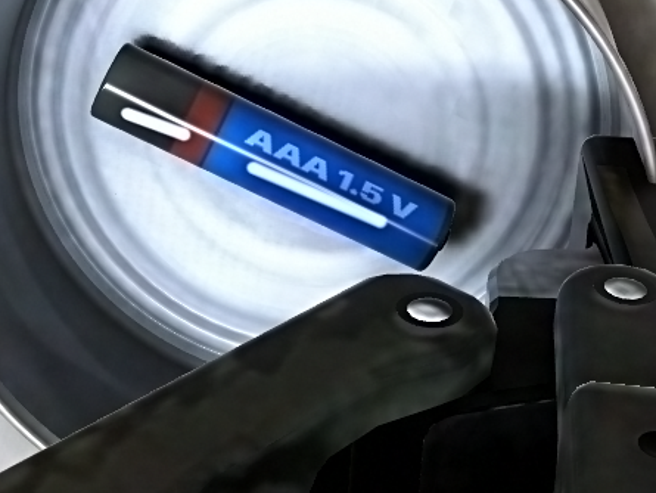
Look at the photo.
**In this picture, how far from the camera is point [65, 434]? Reply in plain English.**
Around 7.0 inches.

**How far apart, point to point, are point [351, 90] and the small battery at [285, 154]? Reply in plain English.**
Best guess: 0.6 inches.

**distance camera the small battery at [285, 154]
Reply in plain English.**
It's roughly 7.0 inches from the lens.

**how far away is point [93, 185] from the camera in this shot
Reply in plain English.**
Roughly 7.6 inches from the viewpoint.

**Depth reading at point [351, 90]? Reply in plain English.**
That's 7.2 inches.

**depth from camera for point [636, 167]
Reply in plain English.**
It's about 6.0 inches away.

**For this image, determine the depth of point [37, 406]. Reply in plain English.**
Approximately 7.0 inches.

